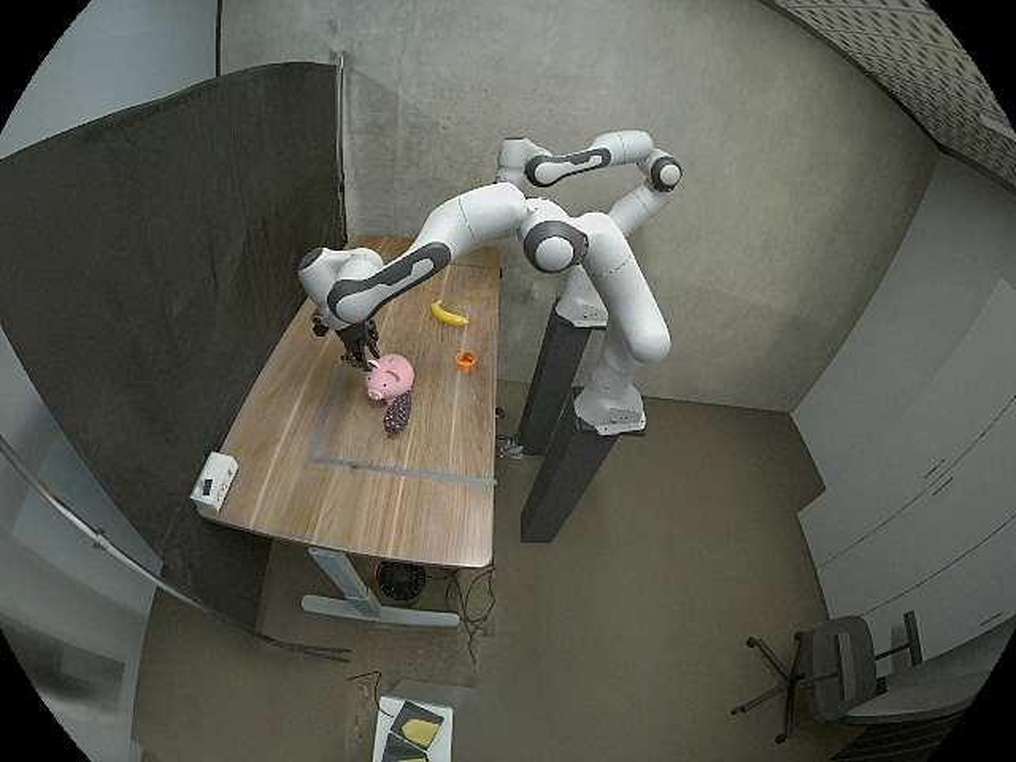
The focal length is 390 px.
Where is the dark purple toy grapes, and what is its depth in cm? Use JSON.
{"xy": [394, 410], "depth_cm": 94.9}
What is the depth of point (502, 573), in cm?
156.6
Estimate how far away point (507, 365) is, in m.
2.33
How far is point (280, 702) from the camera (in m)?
0.96
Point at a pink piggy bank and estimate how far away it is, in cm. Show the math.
Location: (394, 381)
Edges: (365, 387), (412, 372)
Size in the image = sqrt((412 - 365)^2 + (387 - 372)^2) = 49 px
Real size ≈ 13.0 cm
Distance from the camera = focal length * real size / size in the image = 390 * 13.0 / 49 = 103.5 cm
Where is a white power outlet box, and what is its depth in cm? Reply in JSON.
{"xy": [216, 475], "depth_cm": 72.5}
